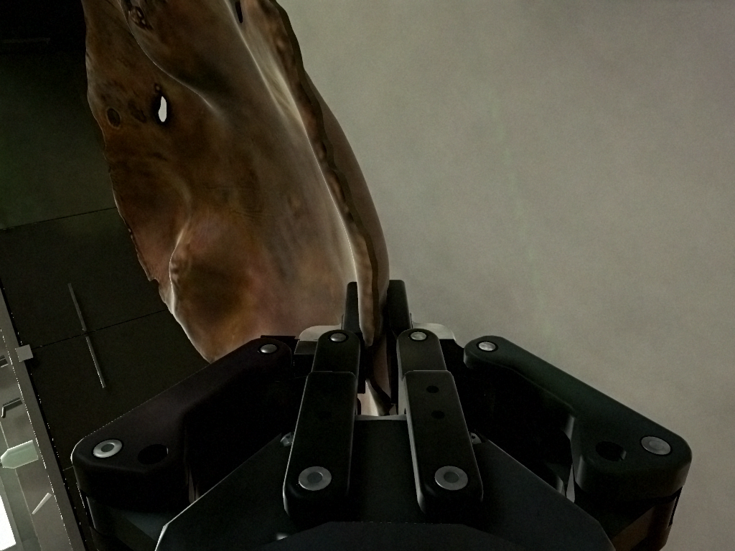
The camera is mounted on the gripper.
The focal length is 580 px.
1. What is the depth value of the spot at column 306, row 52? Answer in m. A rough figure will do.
Its depth is about 0.33 m.
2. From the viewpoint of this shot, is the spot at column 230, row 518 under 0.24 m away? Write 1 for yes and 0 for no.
1
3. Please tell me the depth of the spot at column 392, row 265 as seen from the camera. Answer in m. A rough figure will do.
0.32 m, roughly.
